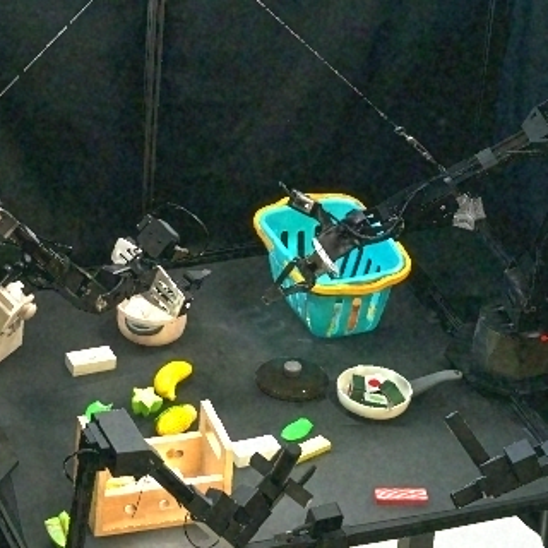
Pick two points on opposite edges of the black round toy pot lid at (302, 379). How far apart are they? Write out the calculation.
Physical size ≈ 11.3 cm
Endpoints: (255, 379), (328, 379)
Size in pixels = 328 - 255 = 73 px
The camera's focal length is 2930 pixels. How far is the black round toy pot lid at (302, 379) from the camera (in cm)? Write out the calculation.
Depth = focal length * physical size / size in pixels = 2930 * 11.3 / 73 = 453.5 cm
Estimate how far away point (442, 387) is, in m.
4.574
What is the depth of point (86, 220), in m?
4.748
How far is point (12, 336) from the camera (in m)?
4.580
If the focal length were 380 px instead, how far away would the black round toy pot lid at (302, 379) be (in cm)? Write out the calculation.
Depth = focal length * physical size / size in pixels = 380 * 11.3 / 73 = 58.8 cm
